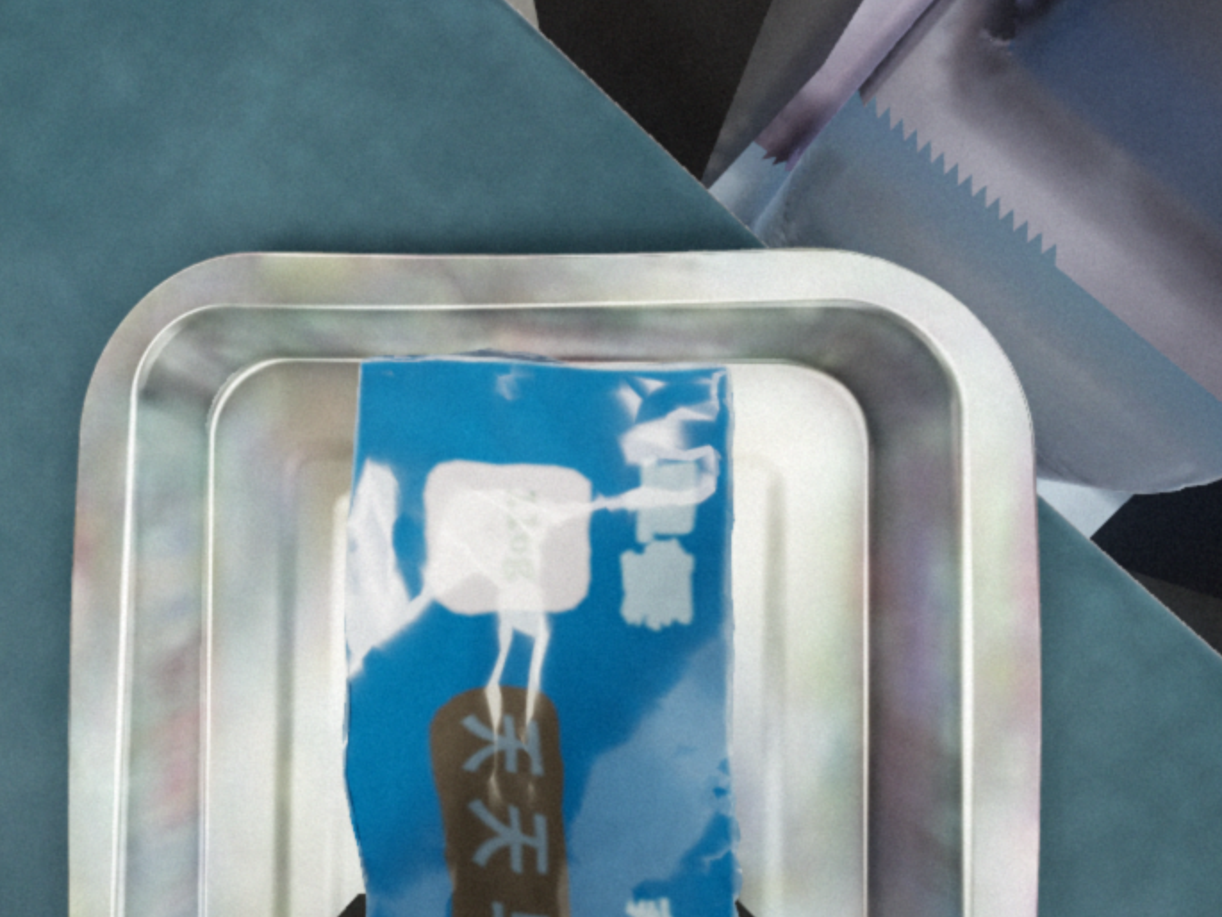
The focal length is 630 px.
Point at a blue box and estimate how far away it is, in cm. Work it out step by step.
Position in the image: (598, 914)
Endpoints: (344, 714), (733, 714)
Size in the image = 733 - 344 = 389 px
Real size ≈ 5.3 cm
Depth = focal length · real size / size in the image = 630 · 5.3 / 389 = 8.6 cm
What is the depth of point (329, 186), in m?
0.142
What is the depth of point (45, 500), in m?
0.148
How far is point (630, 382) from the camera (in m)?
0.084
